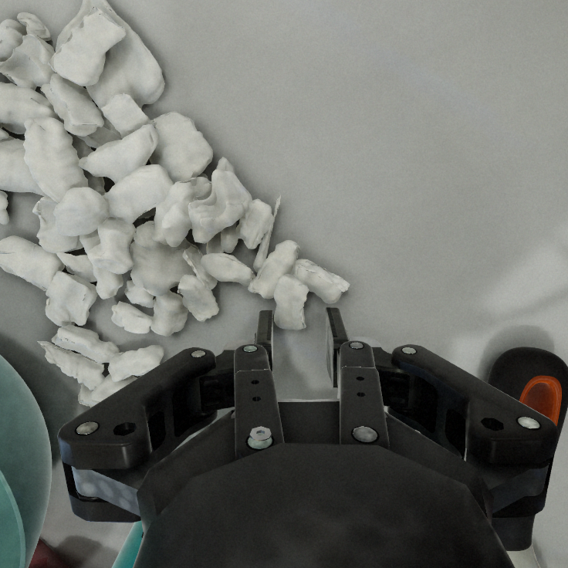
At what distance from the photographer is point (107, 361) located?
0.221 metres

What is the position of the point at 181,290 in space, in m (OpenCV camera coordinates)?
(-0.045, 0.003, 0.198)

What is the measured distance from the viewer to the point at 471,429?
0.388 feet

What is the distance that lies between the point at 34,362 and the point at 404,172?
0.204 metres

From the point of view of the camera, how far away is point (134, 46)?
0.577 ft

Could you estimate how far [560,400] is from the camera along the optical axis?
0.673 ft

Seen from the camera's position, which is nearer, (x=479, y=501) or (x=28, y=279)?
(x=479, y=501)

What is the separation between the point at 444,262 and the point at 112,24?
0.560 ft

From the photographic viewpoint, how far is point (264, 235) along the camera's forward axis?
20.0cm

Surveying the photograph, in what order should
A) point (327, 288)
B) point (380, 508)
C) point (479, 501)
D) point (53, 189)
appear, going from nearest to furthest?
point (380, 508)
point (479, 501)
point (53, 189)
point (327, 288)

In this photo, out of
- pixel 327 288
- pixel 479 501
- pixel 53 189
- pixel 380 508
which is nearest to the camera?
pixel 380 508

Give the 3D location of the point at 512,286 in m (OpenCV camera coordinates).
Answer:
(0.111, 0.001, 0.215)

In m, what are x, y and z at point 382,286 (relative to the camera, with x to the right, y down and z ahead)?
(0.048, 0.001, 0.215)

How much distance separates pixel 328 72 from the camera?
186mm

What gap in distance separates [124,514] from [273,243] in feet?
0.413

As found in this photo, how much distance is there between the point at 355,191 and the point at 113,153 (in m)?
0.103

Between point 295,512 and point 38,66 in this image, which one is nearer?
point 295,512

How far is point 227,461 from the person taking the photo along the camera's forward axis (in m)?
0.108

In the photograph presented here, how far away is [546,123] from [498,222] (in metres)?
0.045

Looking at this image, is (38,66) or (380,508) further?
(38,66)

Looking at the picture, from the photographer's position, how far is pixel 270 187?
200 mm

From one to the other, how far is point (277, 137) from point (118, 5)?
8.0 centimetres

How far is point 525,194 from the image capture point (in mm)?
201
